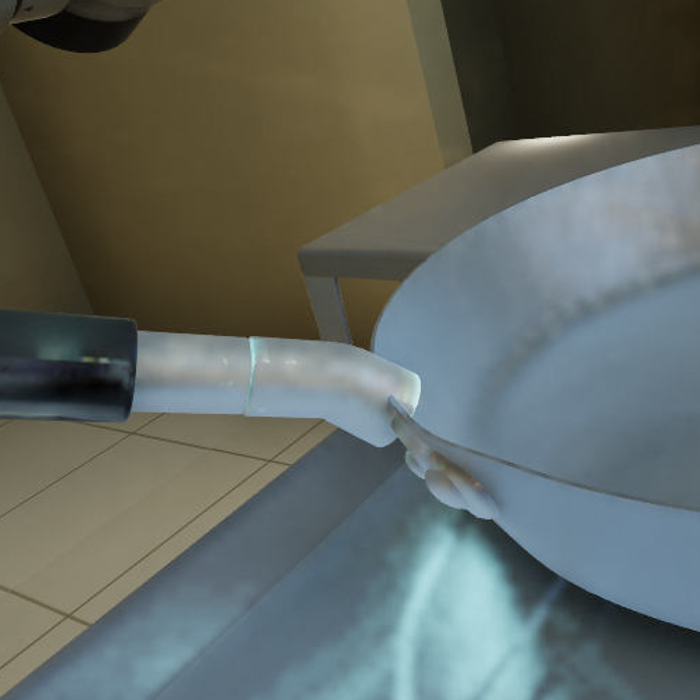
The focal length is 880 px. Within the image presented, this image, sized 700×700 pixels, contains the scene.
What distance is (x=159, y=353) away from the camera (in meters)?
0.237

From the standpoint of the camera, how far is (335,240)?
1.496 meters

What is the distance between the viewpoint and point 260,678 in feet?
0.836

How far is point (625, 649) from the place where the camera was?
0.732 feet

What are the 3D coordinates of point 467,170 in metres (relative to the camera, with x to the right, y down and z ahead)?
(0.237, -0.359, 1.737)

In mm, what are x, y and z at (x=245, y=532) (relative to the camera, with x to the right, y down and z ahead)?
(-34, 62, 309)

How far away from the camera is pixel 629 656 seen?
0.221 metres

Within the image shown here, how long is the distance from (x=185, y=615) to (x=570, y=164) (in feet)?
4.698

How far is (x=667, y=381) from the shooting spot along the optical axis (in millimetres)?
328

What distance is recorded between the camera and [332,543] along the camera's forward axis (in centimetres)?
30.3

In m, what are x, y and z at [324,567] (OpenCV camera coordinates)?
(-0.007, 0.070, 0.292)

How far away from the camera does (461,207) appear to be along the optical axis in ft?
4.888

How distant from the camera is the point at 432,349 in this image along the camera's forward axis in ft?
1.109
